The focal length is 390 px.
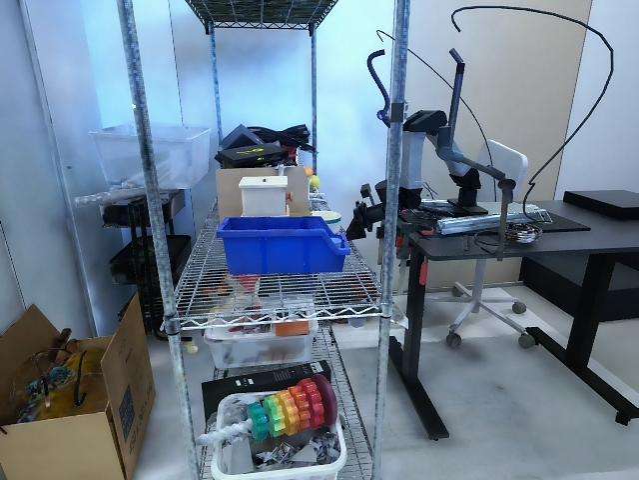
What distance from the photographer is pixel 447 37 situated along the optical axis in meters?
2.116

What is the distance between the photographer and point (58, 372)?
51.08 inches

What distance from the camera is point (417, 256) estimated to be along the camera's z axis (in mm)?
1439

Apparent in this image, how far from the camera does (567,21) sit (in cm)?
217.9

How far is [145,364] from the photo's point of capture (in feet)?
5.080

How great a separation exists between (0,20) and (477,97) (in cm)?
219.2

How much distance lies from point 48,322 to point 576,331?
7.049ft

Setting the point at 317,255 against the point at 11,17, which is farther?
the point at 11,17

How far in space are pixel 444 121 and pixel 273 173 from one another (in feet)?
2.303

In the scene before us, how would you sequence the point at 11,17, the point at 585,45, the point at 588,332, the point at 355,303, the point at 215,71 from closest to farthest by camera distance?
the point at 355,303
the point at 11,17
the point at 588,332
the point at 215,71
the point at 585,45

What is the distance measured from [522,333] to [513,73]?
1440 mm

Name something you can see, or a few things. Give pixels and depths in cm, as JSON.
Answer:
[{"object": "office chair", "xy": [517, 306], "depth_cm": 227.6}, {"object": "flat black box", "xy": [597, 200], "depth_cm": 157.8}, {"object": "blue plastic bin", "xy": [245, 251], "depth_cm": 106.9}]

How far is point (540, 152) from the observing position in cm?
241.0

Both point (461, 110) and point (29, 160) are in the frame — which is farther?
point (461, 110)

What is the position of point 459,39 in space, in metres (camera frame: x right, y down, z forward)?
(0.761, -1.086, 2.129)

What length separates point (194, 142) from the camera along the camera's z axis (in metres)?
1.751

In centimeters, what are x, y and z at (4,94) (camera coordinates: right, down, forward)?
(-107.8, -49.7, 134.2)

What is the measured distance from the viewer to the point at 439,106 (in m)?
2.230
